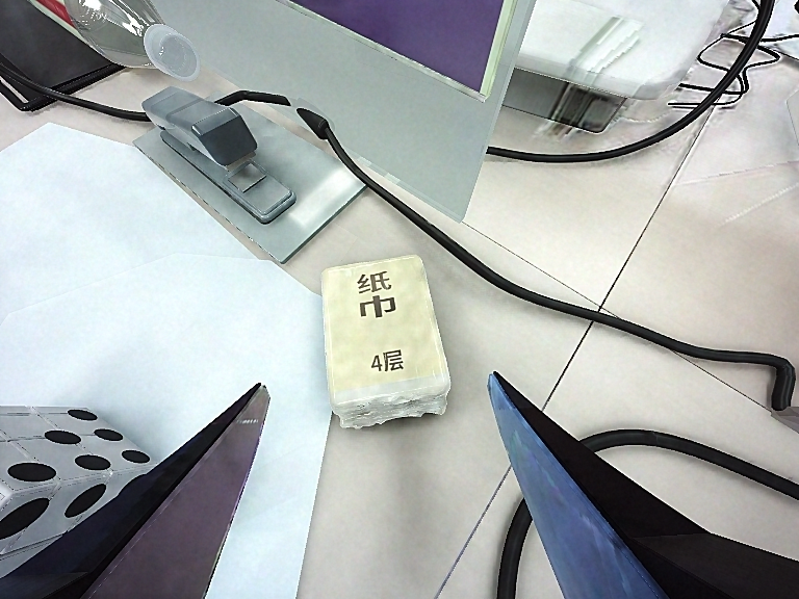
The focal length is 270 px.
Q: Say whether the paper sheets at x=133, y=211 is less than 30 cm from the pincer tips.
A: Yes.
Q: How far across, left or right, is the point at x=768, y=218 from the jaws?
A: Right: 27.6 cm.
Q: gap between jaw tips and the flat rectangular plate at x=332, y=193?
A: 15.3 cm.
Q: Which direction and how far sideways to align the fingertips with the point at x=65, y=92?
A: Left: 29.1 cm.
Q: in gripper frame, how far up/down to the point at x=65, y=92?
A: Up: 12.7 cm.
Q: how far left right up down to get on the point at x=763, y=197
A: Right: 28.3 cm, then up: 5.1 cm.
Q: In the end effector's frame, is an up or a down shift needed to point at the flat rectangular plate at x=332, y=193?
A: Up.
